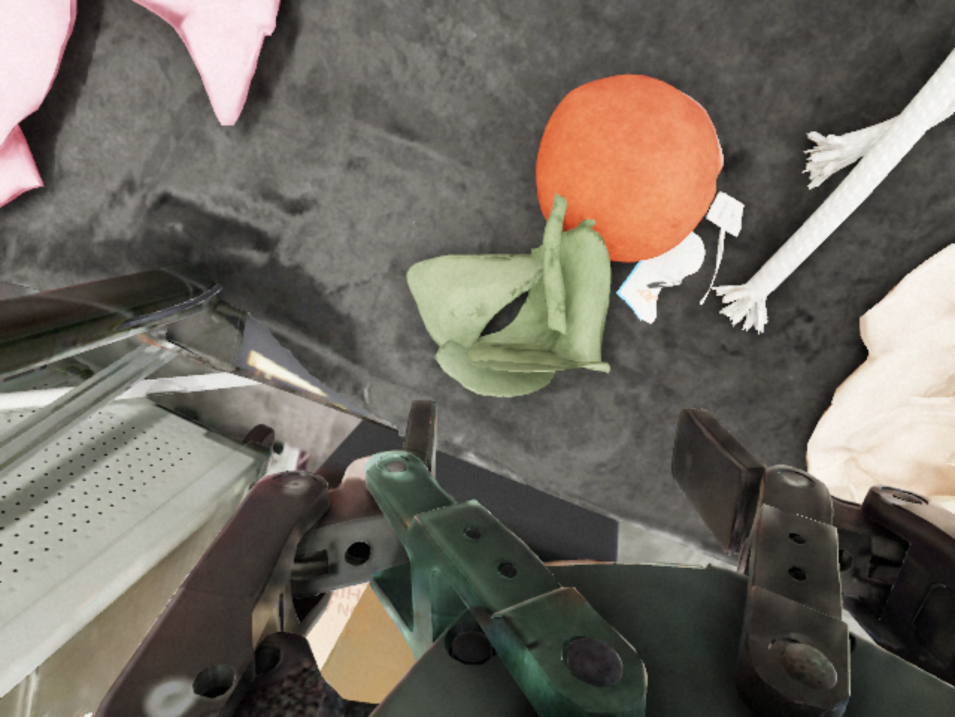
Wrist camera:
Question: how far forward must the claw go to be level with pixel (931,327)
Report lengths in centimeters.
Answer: 10.4 centimeters

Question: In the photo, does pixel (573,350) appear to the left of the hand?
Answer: Nope

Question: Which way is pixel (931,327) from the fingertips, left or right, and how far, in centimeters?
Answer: Right: 19.5 centimeters

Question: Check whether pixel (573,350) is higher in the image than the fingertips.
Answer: Yep

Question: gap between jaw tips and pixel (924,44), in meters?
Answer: 0.257 meters

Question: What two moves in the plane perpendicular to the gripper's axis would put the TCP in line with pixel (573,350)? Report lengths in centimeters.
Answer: Right: 3.0 centimeters, down: 1.4 centimeters

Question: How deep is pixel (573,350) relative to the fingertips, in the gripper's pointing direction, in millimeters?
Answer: 128 millimeters

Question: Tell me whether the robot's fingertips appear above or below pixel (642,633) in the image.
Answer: Above

